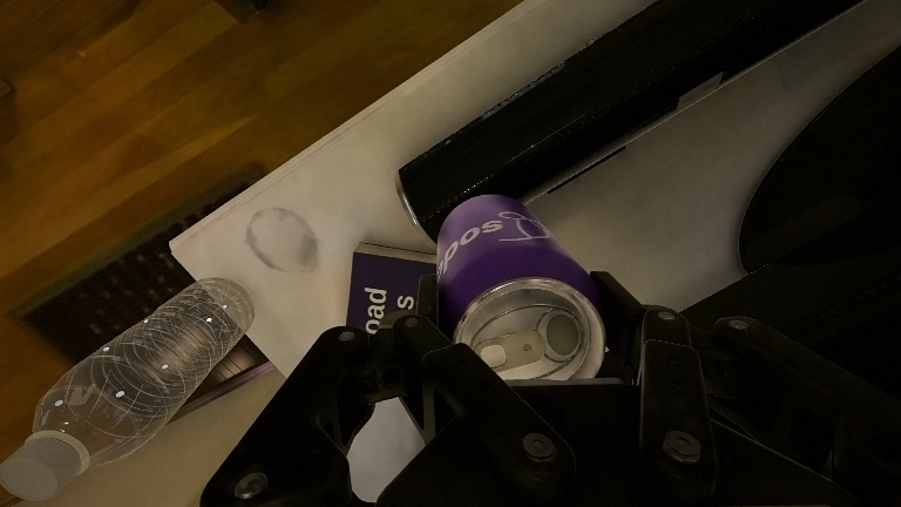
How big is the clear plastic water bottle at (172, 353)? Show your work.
Real size ~ 16.3 cm
Edge pixels: (63, 441), (250, 293)
Apparent size = sqrt((250 - 63)**2 + (441 - 293)**2) = 238 px
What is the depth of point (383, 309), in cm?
35.2
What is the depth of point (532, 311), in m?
0.135
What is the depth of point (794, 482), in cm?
6.8
